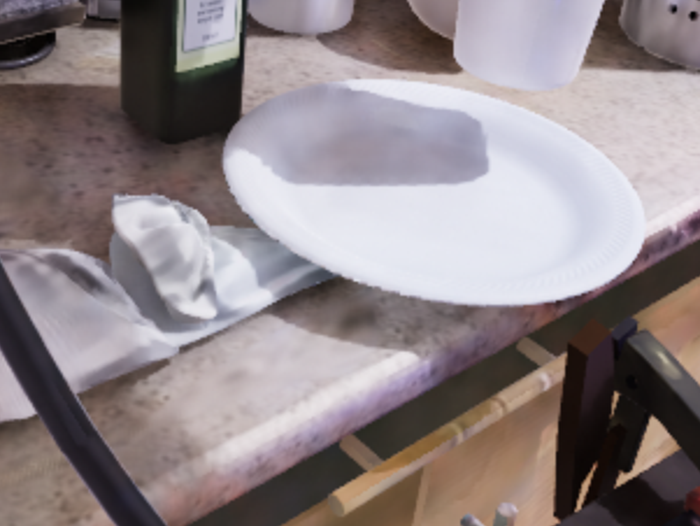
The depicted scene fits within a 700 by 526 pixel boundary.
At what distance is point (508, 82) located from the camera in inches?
25.14

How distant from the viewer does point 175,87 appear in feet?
2.146

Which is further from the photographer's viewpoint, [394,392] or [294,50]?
[294,50]

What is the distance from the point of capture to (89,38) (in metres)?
0.773

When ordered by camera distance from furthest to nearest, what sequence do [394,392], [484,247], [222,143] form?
[222,143] > [484,247] > [394,392]

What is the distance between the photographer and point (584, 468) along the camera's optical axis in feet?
2.120

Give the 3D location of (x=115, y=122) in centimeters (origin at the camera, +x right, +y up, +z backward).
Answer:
(-13.5, 8.1, -69.2)

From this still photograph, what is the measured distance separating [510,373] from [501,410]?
0.215 ft

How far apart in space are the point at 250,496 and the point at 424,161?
0.709 ft

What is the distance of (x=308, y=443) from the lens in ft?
1.713

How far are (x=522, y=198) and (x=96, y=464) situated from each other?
55.1cm

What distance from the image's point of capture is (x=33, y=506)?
1.507ft

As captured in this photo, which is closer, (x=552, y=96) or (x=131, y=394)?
(x=131, y=394)

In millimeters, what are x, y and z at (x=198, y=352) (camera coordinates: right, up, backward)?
(-67, -40, -540)

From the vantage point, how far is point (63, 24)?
741 mm

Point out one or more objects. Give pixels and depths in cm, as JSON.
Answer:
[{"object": "white plate", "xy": [382, 145], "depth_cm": 69.2}]

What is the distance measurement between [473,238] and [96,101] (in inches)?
9.60

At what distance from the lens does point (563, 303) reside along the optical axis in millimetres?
623
